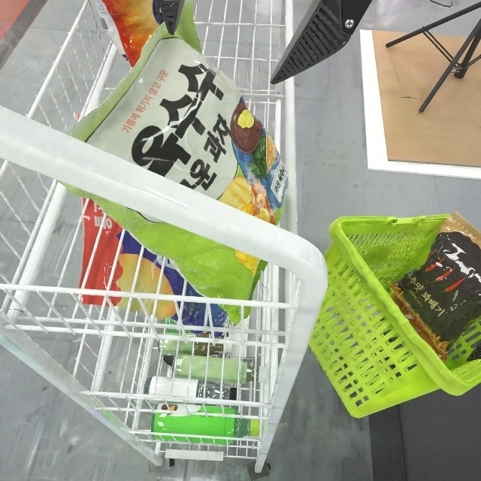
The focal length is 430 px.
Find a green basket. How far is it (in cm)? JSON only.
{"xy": [433, 376], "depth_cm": 47.3}
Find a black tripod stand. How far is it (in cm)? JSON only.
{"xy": [439, 83], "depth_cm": 183.6}
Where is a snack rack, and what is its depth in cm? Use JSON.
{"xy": [201, 216], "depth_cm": 20.4}
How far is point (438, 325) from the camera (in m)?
0.716
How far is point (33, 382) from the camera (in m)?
1.237
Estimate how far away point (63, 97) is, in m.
1.938
